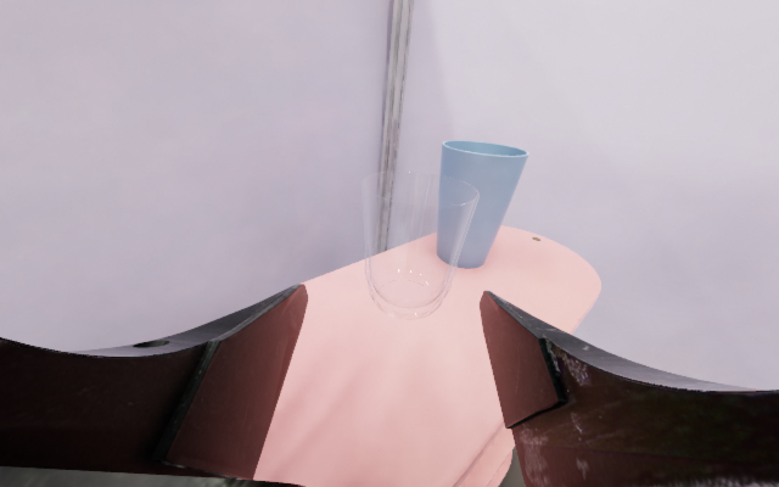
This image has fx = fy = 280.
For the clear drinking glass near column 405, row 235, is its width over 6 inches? No.
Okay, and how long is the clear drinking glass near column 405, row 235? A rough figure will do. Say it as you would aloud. Five inches.
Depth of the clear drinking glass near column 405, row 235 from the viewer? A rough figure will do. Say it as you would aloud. Seven inches.
